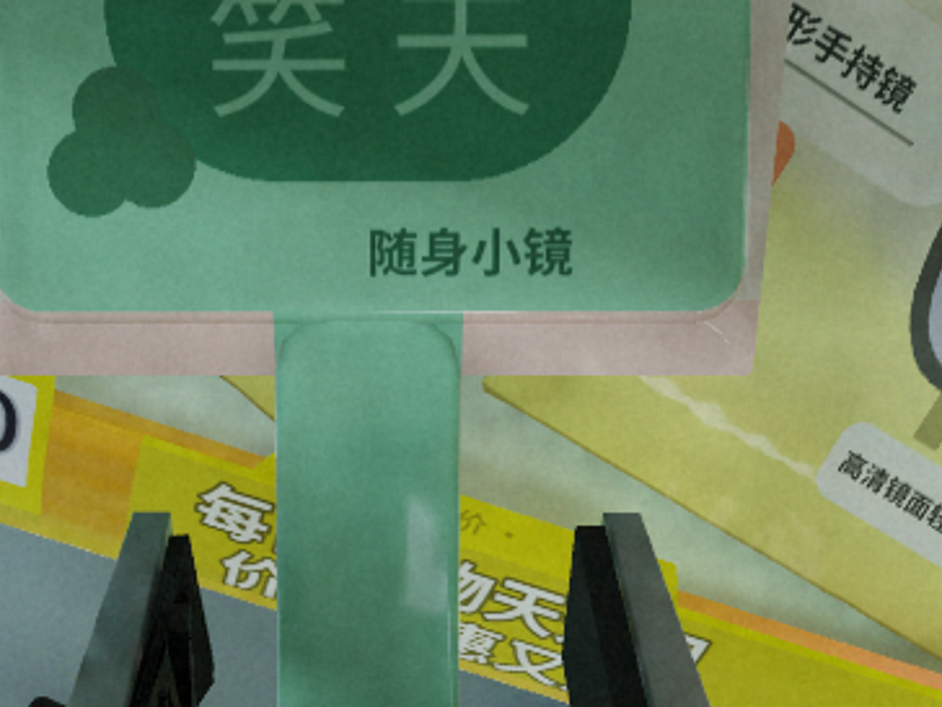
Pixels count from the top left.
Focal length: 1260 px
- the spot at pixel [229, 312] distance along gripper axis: 1.0 inches
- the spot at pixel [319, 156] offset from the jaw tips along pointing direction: 1.4 inches
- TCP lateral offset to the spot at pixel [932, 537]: 3.9 inches to the right
